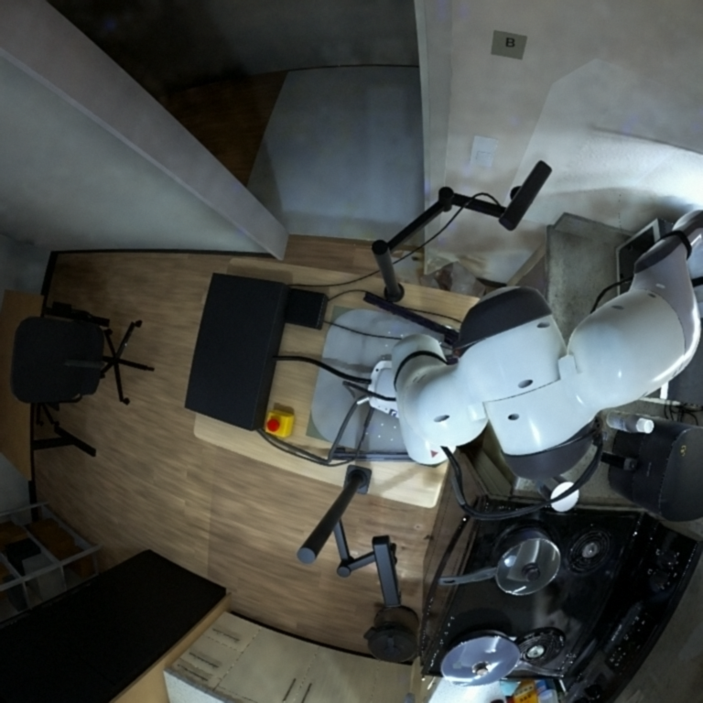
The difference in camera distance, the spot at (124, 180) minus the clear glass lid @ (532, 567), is 13.8 inches.
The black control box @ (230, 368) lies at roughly 42.2 inches from the camera.
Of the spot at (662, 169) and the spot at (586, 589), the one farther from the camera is the spot at (586, 589).
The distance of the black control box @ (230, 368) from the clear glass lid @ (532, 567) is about 42.6 inches.
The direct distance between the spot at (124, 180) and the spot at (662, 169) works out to 68.4 inches.
